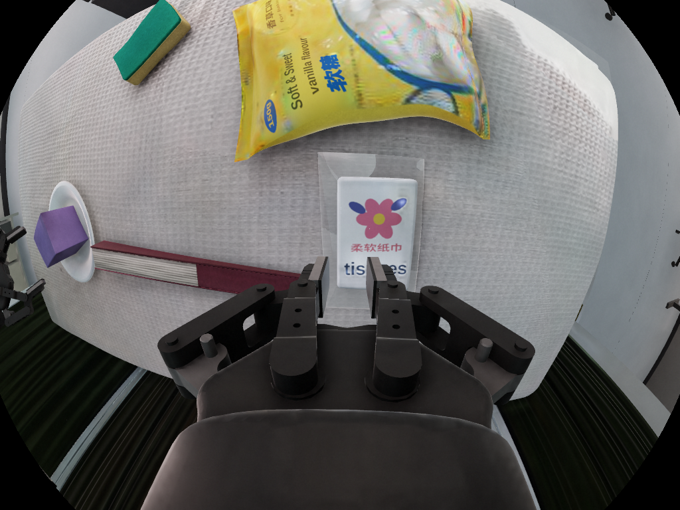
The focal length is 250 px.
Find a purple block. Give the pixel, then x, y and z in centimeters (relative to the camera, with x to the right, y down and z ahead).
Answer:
(64, 229), at (-40.8, -3.8, 21.3)

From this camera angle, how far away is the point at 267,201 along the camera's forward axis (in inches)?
9.24

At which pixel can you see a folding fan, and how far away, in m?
[121, 256], 0.239 m

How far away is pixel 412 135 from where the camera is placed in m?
0.21

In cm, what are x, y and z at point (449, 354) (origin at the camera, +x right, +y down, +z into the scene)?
(4.5, 4.1, 9.2)

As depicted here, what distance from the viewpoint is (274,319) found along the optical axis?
110 millimetres

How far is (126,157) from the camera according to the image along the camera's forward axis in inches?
8.64

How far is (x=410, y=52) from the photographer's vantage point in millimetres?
142

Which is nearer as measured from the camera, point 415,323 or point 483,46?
point 415,323

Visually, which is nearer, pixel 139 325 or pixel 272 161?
pixel 272 161

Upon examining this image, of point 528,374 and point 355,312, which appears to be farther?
point 528,374

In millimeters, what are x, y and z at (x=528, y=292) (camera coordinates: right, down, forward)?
(240, 48, 257)

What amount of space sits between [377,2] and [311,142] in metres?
0.14

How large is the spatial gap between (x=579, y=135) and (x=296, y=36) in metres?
0.34

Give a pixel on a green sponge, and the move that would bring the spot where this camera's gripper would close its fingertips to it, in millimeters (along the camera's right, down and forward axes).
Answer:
(151,46), offset (-211, -240, -2)

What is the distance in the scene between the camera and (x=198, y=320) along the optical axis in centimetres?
8.4

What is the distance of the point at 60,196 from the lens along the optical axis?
8.73 inches

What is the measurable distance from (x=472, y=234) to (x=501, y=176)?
69mm

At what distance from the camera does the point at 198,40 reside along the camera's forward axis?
0.17 meters

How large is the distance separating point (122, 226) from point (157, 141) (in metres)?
0.13
